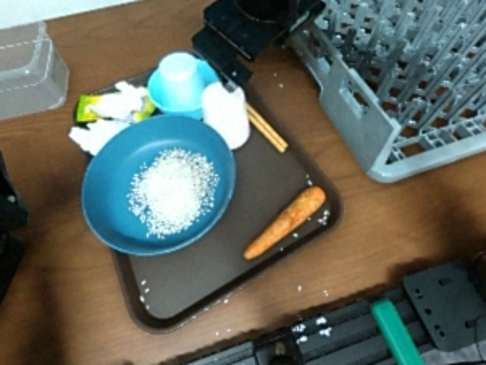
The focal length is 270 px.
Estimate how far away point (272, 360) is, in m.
0.256
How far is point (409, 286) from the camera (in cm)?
29.5
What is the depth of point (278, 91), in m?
0.495
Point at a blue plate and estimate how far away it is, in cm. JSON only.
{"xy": [162, 133], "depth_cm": 42.9}
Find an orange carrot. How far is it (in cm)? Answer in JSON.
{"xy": [317, 196], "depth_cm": 35.3}
